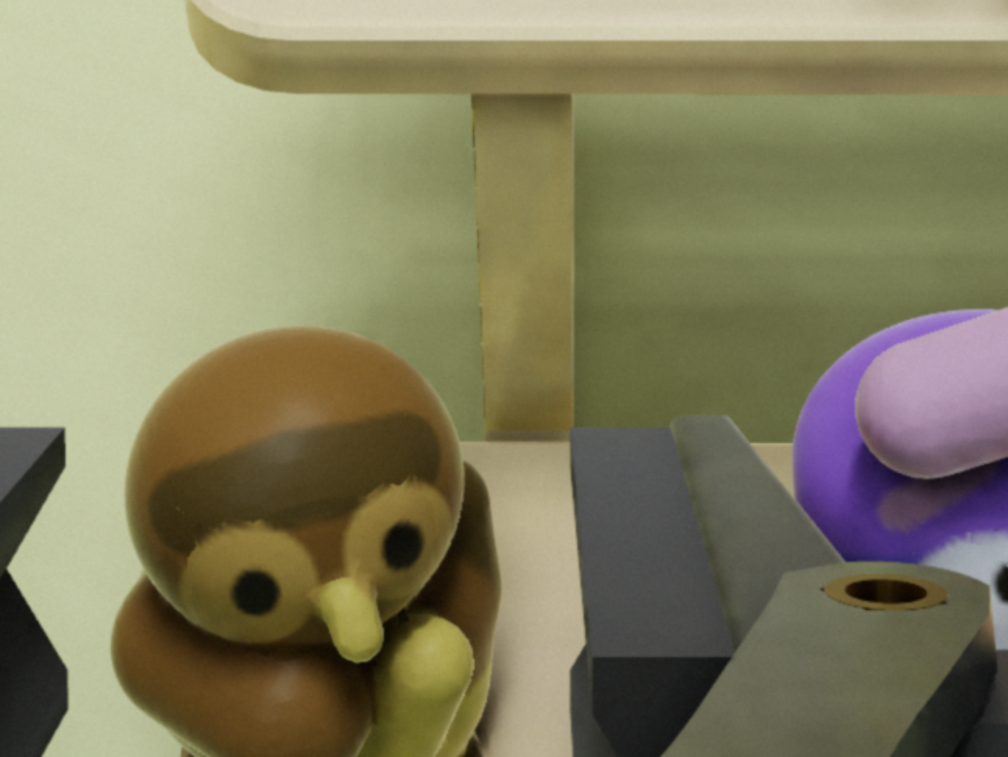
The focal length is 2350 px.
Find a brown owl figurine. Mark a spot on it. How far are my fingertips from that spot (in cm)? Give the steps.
Where the fingertips would meet: at (318, 566), depth ~ 17.7 cm
Brown owl figurine: at (317, 495), depth ~ 17.4 cm
Forward = object depth - fingertip depth = 17.4 - 17.7 = -0.3 cm
Right of the fingertips ~ 0.0 cm
Down from the fingertips ~ -0.6 cm
Distance = sqrt(forward**2 + right**2 + down**2) = sqrt((-0.3)**2 + 0.0**2 + (-0.6)**2) = 0.7 cm
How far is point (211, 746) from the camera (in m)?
0.181
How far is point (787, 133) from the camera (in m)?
0.324
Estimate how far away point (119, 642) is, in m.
0.187
